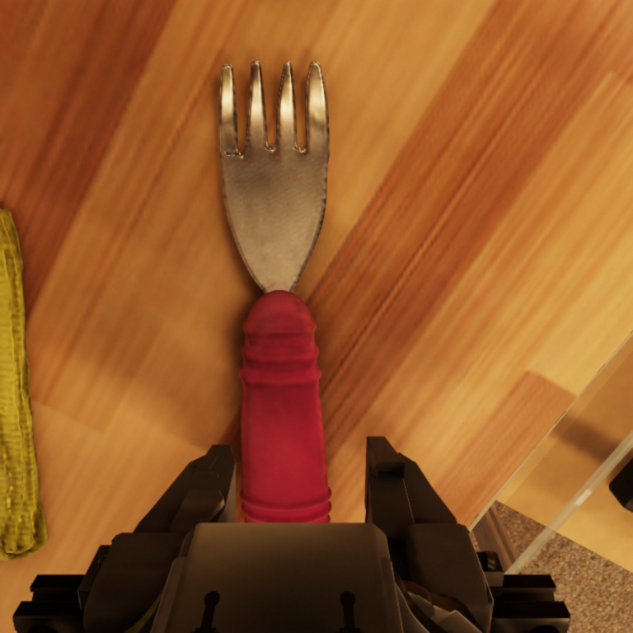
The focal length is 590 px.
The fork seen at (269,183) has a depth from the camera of 13.8 centimetres.
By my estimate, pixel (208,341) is 15.3 centimetres from the camera.
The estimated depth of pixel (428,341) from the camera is 15.4 centimetres.
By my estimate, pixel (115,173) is 13.9 centimetres from the camera.
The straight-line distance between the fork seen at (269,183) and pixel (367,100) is 2.9 centimetres.
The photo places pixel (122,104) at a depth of 13.4 centimetres.
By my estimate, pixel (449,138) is 13.7 centimetres from the camera.
